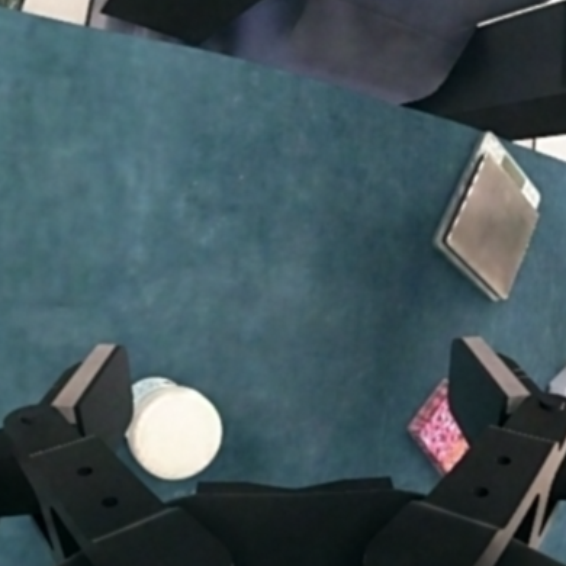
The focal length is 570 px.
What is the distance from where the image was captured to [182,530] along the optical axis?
63mm

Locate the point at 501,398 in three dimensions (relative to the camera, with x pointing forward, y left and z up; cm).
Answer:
(10.8, -4.4, -2.4)

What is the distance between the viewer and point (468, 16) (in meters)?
0.60

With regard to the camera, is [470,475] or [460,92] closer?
[470,475]

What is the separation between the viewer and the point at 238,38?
71.6cm

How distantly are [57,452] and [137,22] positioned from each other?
67.2cm

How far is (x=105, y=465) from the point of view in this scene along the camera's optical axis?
7.9 cm

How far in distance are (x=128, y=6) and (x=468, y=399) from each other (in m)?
0.62

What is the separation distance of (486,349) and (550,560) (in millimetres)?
73

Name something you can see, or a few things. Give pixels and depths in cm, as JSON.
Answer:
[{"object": "digital kitchen scale", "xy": [495, 203], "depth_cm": 48.2}]

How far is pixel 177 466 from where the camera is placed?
0.31m

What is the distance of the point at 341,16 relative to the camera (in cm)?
60.3

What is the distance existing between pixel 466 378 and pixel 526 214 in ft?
1.41

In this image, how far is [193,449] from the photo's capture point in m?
0.32

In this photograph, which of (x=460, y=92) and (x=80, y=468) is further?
(x=460, y=92)

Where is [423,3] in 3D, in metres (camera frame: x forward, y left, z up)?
(0.586, -0.161, 0.324)

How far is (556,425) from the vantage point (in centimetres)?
9.3
